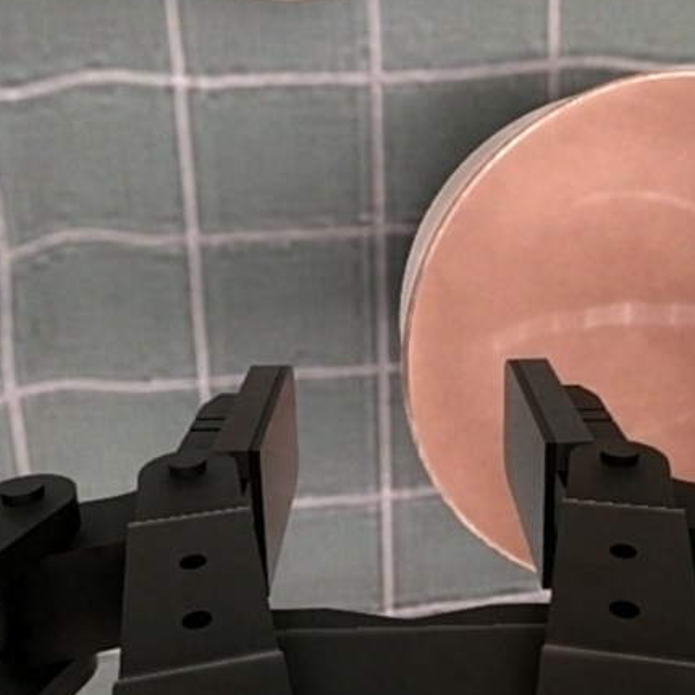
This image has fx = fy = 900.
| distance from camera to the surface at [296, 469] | 0.159 m. |
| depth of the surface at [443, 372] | 0.225 m. |
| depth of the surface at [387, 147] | 0.227 m. |
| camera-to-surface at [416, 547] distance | 0.265 m. |
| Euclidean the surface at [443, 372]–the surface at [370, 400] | 0.030 m. |
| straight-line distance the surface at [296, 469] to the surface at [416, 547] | 0.115 m. |
